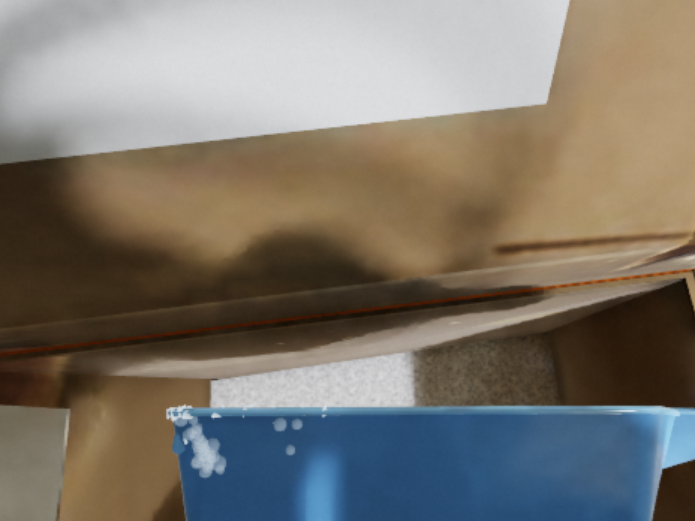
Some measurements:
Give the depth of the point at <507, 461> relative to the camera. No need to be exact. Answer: 2 inches
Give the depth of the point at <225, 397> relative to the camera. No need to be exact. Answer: 14 inches
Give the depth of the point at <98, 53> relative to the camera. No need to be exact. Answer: 3 inches
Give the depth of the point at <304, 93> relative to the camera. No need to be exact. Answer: 3 inches
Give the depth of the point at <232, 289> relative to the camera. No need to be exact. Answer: 5 inches
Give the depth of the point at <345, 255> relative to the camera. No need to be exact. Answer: 4 inches
